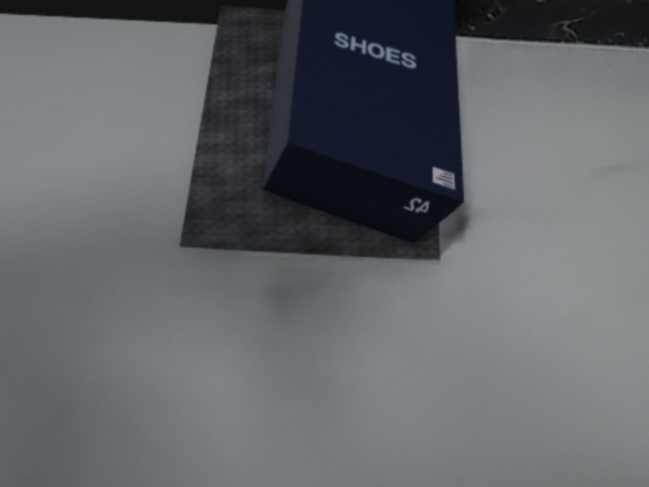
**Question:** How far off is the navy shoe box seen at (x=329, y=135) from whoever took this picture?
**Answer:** about 68.6cm

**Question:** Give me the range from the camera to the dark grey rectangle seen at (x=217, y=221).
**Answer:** about 75.8cm

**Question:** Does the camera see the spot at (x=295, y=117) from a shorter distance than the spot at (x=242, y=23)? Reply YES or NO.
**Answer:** YES

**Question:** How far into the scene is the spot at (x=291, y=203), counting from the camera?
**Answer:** about 77.4cm

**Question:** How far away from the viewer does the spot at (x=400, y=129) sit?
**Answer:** about 69.4cm

